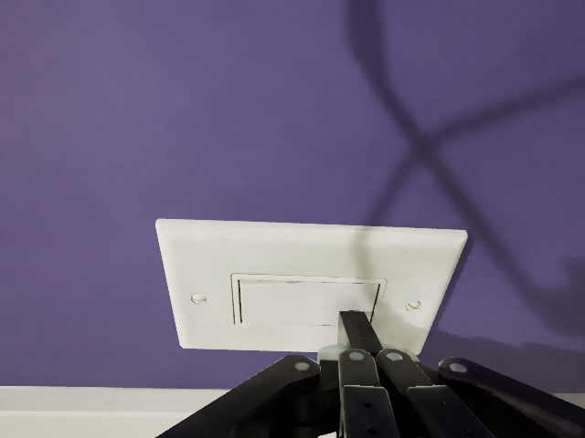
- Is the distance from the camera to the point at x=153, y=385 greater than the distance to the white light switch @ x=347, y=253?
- Yes.
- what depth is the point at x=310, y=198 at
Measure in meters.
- 0.14 m.
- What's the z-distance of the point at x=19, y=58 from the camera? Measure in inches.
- 4 in.
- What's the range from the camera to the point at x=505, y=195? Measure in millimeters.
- 142 mm.
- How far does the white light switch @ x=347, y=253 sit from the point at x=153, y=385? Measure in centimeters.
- 15 cm.
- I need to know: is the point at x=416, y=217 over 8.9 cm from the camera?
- Yes.
